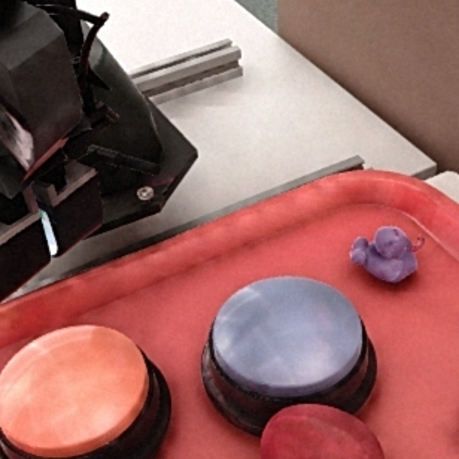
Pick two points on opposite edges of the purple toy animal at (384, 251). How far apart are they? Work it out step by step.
Physical size ≈ 3.6 cm
Edges: (354, 241), (416, 263)
Size in pixels = √((416 - 354)² + (263 - 241)²) = 66 px
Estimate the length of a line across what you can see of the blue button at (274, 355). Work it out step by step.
Physical size ≈ 8.5 cm
Edges: (201, 372), (368, 335)
Size in pixels = √((368 - 201)² + (372 - 335)²) = 171 px
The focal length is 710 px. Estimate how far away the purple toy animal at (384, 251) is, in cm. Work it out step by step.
Distance = focal length × physical size / size in pixels = 710 × 3.6 / 66 = 38.7 cm
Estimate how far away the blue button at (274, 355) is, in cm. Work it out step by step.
Distance = focal length × physical size / size in pixels = 710 × 8.5 / 171 = 35.3 cm
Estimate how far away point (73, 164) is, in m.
0.287
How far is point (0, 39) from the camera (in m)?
0.206
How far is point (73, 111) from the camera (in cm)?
23.3
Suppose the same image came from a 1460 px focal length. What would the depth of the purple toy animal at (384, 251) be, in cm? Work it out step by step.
Distance = focal length × physical size / size in pixels = 1460 × 3.6 / 66 = 79.6 cm
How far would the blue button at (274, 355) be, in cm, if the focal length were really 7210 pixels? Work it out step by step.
Distance = focal length × physical size / size in pixels = 7210 × 8.5 / 171 = 358.4 cm
